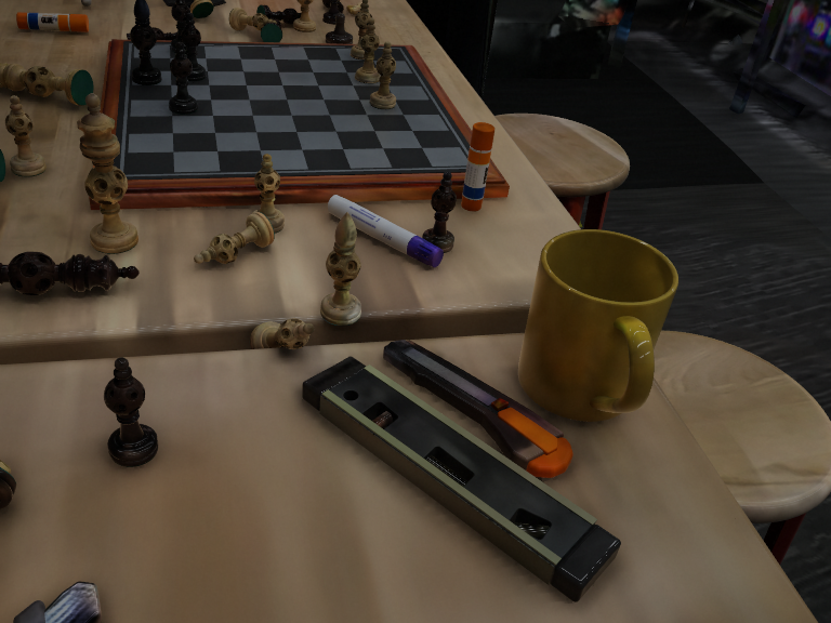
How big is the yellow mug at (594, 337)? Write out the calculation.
True size ≈ 12.8 cm
Edges: (577, 420), (617, 232)
Apparent size = √((617 − 577)² + (420 − 232)²) = 192 px
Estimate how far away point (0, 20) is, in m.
1.026
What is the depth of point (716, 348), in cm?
115.1
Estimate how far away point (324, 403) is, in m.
0.513
